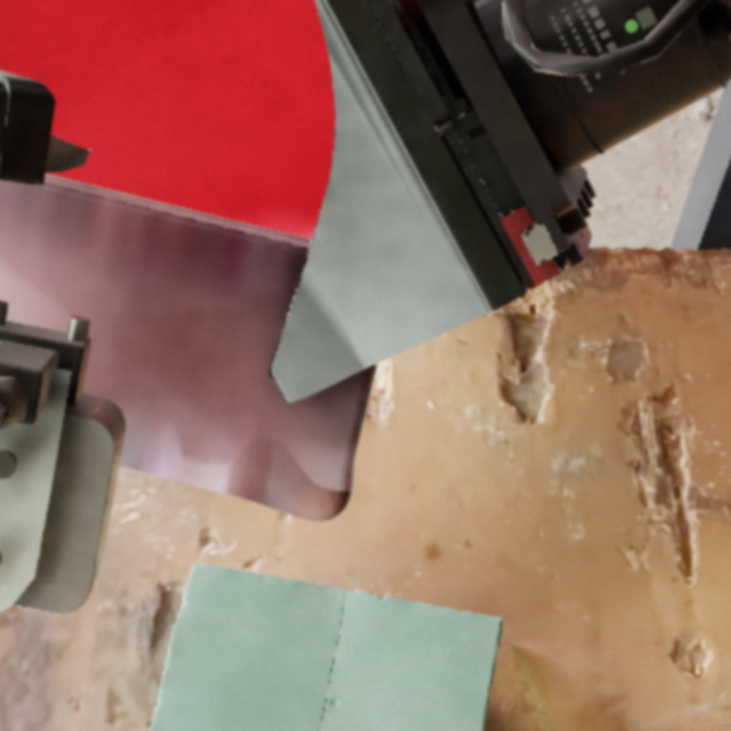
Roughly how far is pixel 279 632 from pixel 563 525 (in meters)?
0.156

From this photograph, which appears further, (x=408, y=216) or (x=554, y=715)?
(x=554, y=715)

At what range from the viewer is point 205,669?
57.3cm

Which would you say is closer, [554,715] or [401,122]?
[401,122]

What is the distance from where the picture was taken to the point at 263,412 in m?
0.513

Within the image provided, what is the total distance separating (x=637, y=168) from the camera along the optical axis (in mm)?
1648

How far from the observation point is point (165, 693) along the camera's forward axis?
0.569 meters

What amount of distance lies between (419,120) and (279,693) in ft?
0.684

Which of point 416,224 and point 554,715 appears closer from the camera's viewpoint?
point 416,224

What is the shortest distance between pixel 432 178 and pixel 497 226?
2.2cm

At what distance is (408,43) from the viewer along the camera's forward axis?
17.99 inches

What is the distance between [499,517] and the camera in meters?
0.689

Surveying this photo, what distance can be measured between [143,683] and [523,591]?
0.497 feet

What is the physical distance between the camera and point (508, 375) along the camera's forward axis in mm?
725

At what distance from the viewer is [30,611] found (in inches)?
26.19

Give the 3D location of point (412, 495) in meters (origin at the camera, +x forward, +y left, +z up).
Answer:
(0.693, -0.019, -0.052)

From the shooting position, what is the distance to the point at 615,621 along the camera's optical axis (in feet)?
2.197

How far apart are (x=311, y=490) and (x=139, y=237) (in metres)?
0.090

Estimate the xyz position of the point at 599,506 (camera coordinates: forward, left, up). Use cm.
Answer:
(69.3, -9.3, -5.6)

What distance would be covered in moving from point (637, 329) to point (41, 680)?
28.5 cm

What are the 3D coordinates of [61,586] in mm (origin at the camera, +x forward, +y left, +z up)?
(349, 62, -45)
